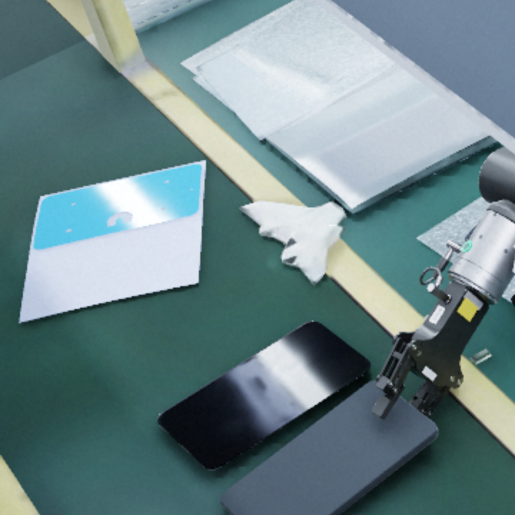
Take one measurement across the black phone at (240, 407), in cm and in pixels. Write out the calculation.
Real span ≈ 19.8 cm
Endpoints: (181, 445), (346, 342)
Span in the image = sqrt((346 - 181)^2 + (445 - 342)^2) = 195 px
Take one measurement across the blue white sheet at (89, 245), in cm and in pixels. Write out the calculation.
Real span ≈ 20.7 cm
Endpoints: (28, 259), (201, 221)
Span in the image = sqrt((201 - 28)^2 + (259 - 221)^2) = 177 px
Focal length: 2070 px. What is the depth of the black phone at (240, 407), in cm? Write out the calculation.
Distance = focal length * real span / span in the image = 2070 * 19.8 / 195 = 210.2 cm
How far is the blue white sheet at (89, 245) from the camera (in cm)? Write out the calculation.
Distance = focal length * real span / span in the image = 2070 * 20.7 / 177 = 242.1 cm
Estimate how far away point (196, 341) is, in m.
2.206
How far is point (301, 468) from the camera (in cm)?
197.4
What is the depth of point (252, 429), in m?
2.045
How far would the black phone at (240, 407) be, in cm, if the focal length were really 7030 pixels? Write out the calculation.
Distance = focal length * real span / span in the image = 7030 * 19.8 / 195 = 713.8 cm
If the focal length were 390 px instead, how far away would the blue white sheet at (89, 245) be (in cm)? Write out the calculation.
Distance = focal length * real span / span in the image = 390 * 20.7 / 177 = 45.6 cm
